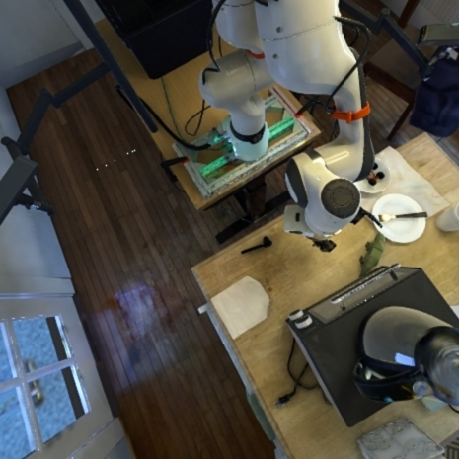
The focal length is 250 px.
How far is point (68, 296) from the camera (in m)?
1.727
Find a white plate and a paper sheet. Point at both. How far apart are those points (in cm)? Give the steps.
White plate: pixel (396, 225), depth ≈ 85.4 cm
Paper sheet: pixel (242, 296), depth ≈ 82.1 cm
Difference across the image ≈ 58.1 cm
Depth difference = 85.4 − 82.1 = 3.3 cm
Distance = √(difference across the image² + depth difference²) = √(58.1² + 3.3²) = 58.2 cm
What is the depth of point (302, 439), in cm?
70.5
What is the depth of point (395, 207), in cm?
87.1
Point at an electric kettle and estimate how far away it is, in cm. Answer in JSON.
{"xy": [437, 353], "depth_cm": 39.1}
